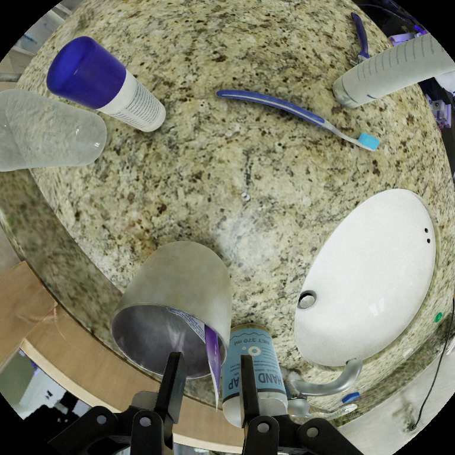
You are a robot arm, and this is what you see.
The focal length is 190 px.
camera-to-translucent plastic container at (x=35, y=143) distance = 7.4 cm
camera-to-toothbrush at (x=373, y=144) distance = 15.5 cm
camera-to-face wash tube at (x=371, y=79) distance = 9.3 cm
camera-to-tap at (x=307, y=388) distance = 21.7 cm
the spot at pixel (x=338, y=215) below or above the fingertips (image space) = above
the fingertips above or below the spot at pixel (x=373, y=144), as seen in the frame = below
